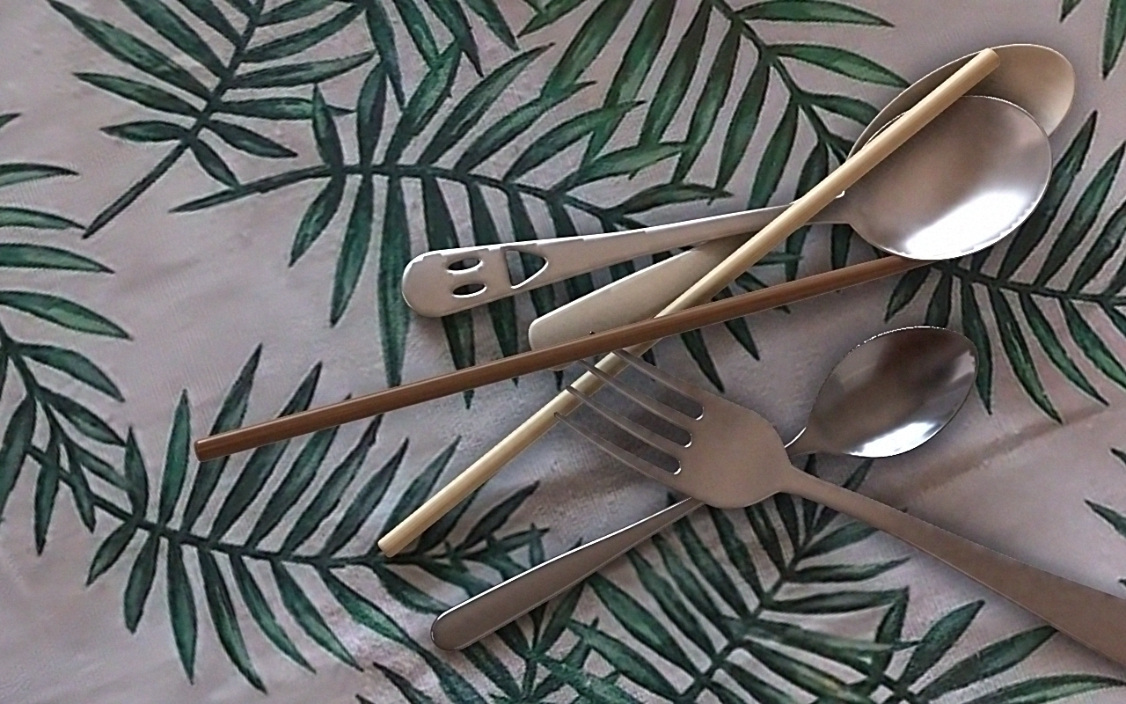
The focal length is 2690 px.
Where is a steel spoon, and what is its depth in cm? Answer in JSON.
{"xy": [927, 390], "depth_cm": 69.7}
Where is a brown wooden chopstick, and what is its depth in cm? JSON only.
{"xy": [208, 446], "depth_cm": 64.5}
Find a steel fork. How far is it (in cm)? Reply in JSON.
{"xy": [740, 462], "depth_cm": 69.2}
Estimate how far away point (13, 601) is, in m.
0.68
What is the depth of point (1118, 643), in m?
0.69
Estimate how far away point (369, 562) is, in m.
0.69
